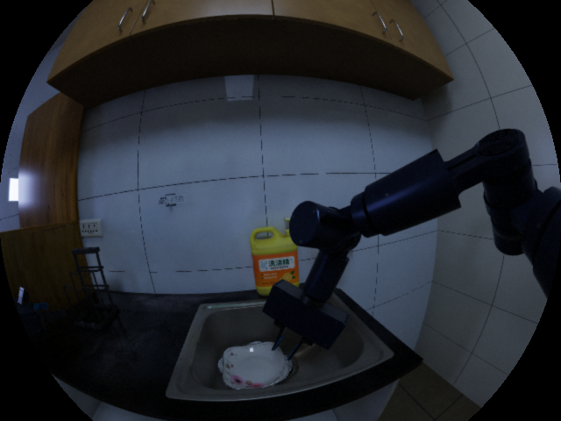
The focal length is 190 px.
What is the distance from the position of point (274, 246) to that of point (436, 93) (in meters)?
1.106

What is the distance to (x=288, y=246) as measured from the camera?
1.901ft

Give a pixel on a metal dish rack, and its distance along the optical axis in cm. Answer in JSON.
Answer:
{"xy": [111, 313], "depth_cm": 38.2}

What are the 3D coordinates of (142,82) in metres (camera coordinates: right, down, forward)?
(-0.516, -0.477, 0.484)

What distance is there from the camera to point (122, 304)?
46.4 cm

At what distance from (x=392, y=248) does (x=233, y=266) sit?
2.182 feet

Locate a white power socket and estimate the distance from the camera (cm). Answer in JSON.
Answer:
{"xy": [90, 230], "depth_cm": 50.9}

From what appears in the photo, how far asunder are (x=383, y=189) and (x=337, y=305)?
427 millimetres

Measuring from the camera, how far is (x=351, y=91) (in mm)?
683

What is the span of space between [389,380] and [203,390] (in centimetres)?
32.6

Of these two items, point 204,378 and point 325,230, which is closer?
point 325,230

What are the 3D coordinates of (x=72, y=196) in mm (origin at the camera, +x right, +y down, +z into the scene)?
(-855, -59, 463)

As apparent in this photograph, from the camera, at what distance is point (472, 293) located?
54.6 cm

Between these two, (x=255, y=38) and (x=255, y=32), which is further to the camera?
(x=255, y=38)

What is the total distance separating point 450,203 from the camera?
0.144m

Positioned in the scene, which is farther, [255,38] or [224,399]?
[255,38]

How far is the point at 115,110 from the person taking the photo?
51.1 cm

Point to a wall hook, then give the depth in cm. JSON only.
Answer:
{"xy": [181, 197], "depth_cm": 59.1}

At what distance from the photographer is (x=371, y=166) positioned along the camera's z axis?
71.0cm

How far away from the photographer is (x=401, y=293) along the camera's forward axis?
78.0 centimetres
